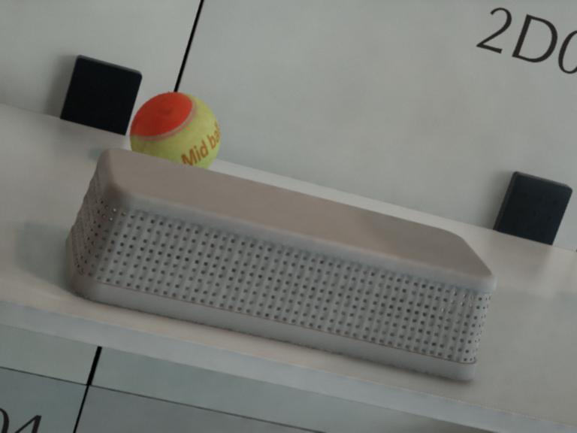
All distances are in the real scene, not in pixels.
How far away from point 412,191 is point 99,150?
11.06 inches

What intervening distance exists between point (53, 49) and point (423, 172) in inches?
12.65

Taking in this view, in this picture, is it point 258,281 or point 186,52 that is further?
point 186,52

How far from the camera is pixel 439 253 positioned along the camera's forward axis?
2.685ft

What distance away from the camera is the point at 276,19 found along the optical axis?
1111mm

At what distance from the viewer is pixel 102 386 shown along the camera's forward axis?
3.899 feet

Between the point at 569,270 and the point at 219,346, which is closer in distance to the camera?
the point at 219,346

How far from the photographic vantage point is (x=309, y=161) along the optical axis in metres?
1.155

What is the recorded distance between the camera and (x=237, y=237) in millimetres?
762

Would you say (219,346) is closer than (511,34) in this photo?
Yes

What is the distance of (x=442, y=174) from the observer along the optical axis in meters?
1.179

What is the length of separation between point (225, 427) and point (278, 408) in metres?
0.049

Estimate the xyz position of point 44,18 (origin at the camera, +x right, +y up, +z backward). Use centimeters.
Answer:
(-18.8, 15.2, -108.1)

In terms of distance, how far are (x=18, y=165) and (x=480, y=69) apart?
0.408 m

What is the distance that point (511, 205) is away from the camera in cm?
118.7

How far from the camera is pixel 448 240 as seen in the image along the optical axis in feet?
2.799

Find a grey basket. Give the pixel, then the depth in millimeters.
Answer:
[357,261], 778 millimeters

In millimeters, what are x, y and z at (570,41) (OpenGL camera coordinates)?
(235, 145, -1160)
